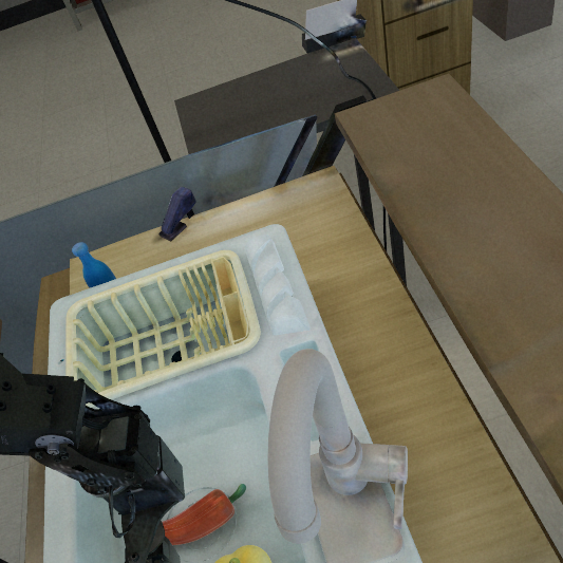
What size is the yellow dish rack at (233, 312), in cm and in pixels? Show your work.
Physical span ≈ 18.5 cm
Edge pixels: (65, 360), (251, 294)
Apparent span = sqrt((251 - 65)^2 + (360 - 294)^2) = 197 px
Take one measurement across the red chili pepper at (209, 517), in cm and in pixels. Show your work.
Physical span ≈ 2.7 cm
Edge pixels: (198, 499), (216, 529)
Apparent span = sqrt((216 - 198)^2 + (529 - 499)^2) = 35 px
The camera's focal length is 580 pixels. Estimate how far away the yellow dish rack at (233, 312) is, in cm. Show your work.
Depth = focal length * physical span / apparent span = 580 * 18.5 / 197 = 54.5 cm
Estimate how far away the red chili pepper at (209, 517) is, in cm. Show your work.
Depth = focal length * physical span / apparent span = 580 * 2.7 / 35 = 44.7 cm
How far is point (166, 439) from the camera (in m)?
0.542
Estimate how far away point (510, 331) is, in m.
0.469
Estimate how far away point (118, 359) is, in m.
0.613
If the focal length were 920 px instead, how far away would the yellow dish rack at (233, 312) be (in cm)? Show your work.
Depth = focal length * physical span / apparent span = 920 * 18.5 / 197 = 86.4 cm
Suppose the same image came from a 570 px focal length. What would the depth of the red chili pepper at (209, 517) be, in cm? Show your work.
Depth = focal length * physical span / apparent span = 570 * 2.7 / 35 = 44.0 cm
